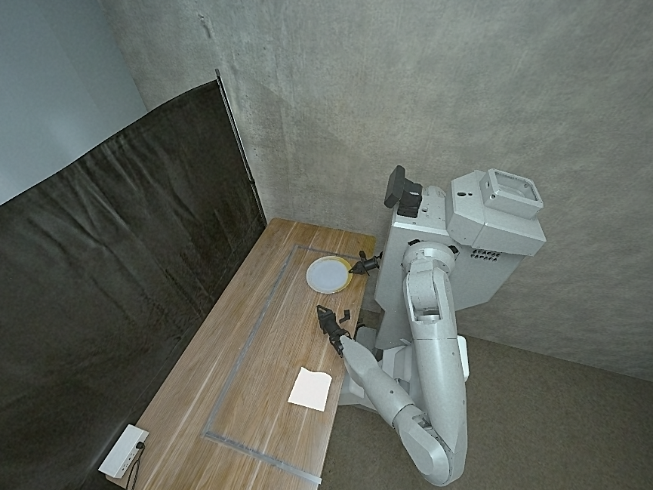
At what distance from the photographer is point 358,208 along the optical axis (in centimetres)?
162.1

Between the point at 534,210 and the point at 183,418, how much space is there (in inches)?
54.19

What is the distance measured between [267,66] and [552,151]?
129.8 centimetres

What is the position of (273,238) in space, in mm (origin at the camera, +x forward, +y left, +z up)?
(1714, 354, 32)

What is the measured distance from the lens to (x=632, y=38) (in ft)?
2.932

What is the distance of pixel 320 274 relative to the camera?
1.502 m

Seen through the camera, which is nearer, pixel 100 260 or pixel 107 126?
pixel 100 260

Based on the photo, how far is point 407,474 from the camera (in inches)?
60.70

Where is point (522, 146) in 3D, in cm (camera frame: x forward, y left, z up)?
(117.4, -83.7, 41.9)

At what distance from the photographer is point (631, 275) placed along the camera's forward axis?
1.432 m

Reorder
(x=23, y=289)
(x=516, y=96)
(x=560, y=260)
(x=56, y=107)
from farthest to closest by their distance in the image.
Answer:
(x=560, y=260) → (x=56, y=107) → (x=516, y=96) → (x=23, y=289)

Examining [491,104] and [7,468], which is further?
[491,104]

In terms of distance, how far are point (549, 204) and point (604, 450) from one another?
165.0 centimetres

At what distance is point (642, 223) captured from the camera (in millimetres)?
1249

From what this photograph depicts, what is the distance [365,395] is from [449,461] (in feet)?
2.998

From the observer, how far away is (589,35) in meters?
0.913

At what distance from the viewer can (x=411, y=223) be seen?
807mm
